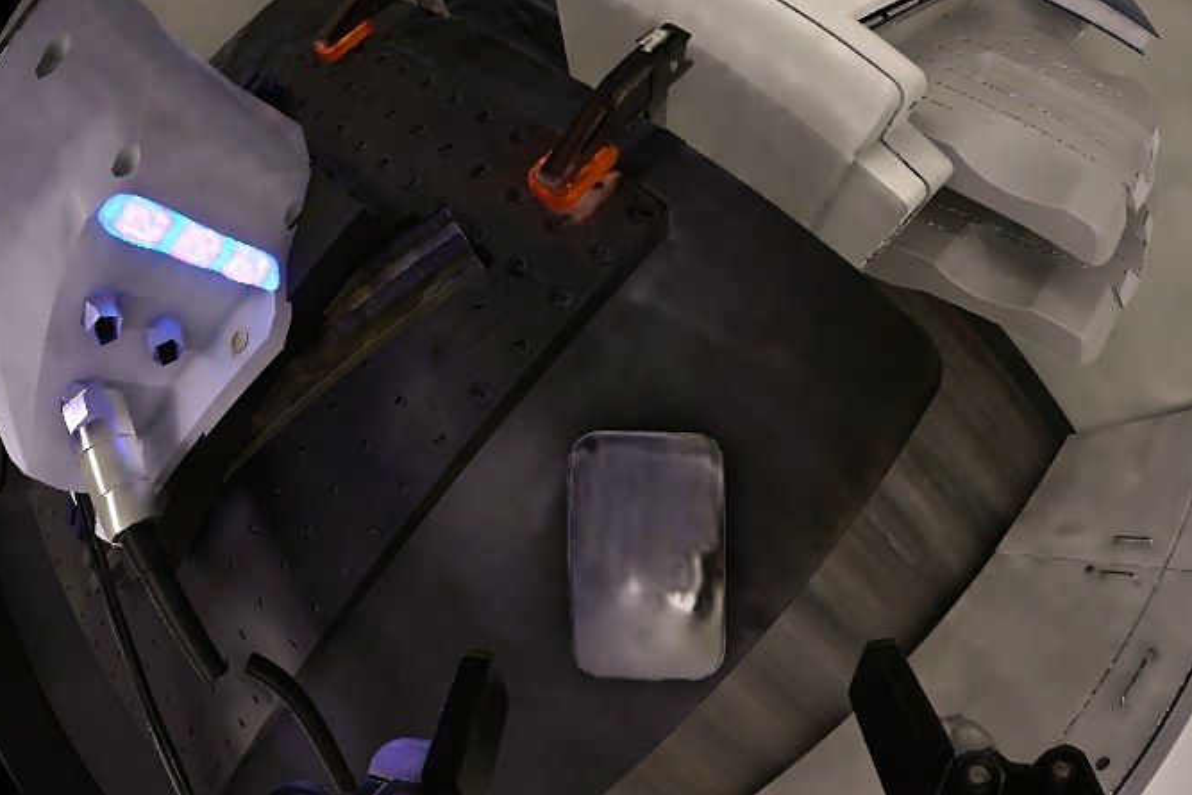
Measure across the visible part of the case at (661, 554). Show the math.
Physical size ≈ 5.8 cm
Edge pixels: (566, 554), (725, 554)
Size in the image = 725 - 566 = 159 px
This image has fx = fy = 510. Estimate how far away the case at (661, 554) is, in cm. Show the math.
Depth = focal length · physical size / size in the image = 510 · 5.8 / 159 = 18.6 cm
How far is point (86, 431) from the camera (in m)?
0.098
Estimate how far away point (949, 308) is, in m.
1.273
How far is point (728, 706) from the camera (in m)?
1.085
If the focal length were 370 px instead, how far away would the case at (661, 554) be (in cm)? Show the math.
Depth = focal length · physical size / size in the image = 370 · 5.8 / 159 = 13.5 cm
